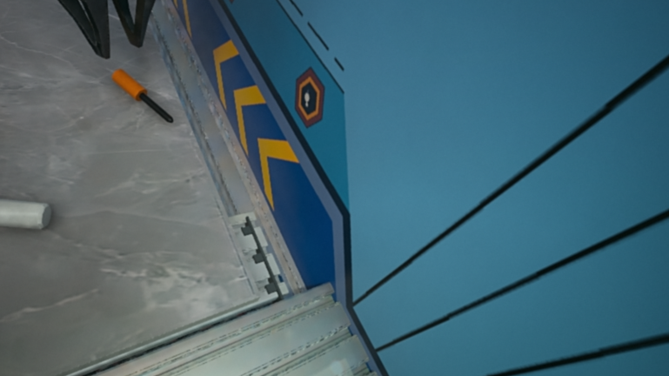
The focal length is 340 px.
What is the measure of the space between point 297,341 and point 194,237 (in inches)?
4.78

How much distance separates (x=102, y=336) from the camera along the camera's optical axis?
0.688 feet

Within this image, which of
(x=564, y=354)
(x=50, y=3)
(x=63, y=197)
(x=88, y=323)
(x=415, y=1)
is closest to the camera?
(x=564, y=354)

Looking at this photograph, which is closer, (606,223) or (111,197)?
(606,223)

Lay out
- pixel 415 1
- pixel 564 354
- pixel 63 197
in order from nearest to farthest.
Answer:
pixel 564 354 → pixel 415 1 → pixel 63 197

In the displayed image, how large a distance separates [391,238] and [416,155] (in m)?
0.061

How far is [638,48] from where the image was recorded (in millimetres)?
121

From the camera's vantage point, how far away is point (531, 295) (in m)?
0.164

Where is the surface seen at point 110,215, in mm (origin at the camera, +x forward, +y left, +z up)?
(258, 185, -22)

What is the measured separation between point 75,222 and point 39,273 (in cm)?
4.4

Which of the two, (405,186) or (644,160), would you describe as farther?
(405,186)

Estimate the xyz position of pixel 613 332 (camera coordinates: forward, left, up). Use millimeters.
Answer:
(142, -107, -56)

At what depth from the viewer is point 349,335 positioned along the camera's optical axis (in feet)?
0.960

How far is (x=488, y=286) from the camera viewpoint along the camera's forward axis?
180 mm

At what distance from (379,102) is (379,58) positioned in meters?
0.026

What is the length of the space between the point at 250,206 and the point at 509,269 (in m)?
0.275

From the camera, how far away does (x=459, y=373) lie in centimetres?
20.6

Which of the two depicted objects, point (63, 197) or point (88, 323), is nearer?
point (88, 323)

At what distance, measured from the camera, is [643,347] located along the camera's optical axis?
13.6cm

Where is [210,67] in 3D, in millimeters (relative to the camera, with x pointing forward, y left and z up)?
(466, 180, 173)

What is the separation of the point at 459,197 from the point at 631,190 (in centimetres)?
6.6

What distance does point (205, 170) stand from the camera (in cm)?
32.1

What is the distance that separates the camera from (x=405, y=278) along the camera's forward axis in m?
0.226
